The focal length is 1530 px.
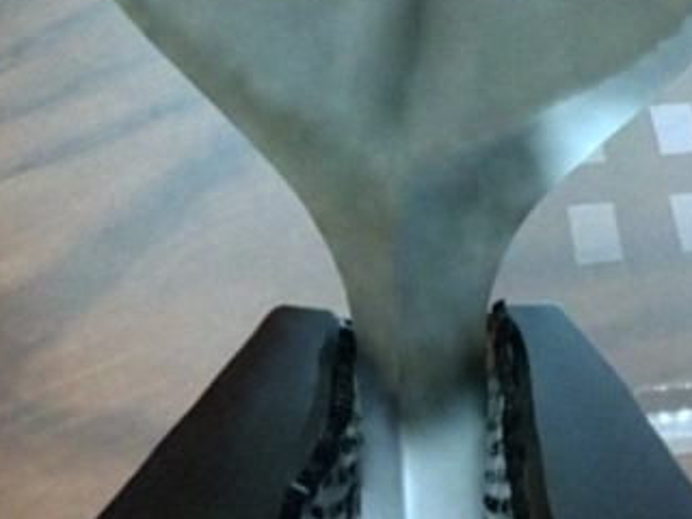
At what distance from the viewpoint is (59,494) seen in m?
0.315

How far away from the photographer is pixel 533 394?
0.076m

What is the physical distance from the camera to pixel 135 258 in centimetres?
27.7

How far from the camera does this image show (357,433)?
0.087 metres

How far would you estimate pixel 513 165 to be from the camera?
74 mm

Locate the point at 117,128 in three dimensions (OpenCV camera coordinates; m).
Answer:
(-0.039, -0.022, 0.260)

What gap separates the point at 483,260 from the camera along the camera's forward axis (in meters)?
0.079

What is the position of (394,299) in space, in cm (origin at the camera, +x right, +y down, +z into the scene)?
(0.3, 0.2, 7.8)

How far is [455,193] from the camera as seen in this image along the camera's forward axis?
7.4cm

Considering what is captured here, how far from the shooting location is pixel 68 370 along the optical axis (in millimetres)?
294

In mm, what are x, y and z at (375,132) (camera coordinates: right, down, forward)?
(1, -6, 74)

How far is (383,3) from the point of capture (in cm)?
7.5
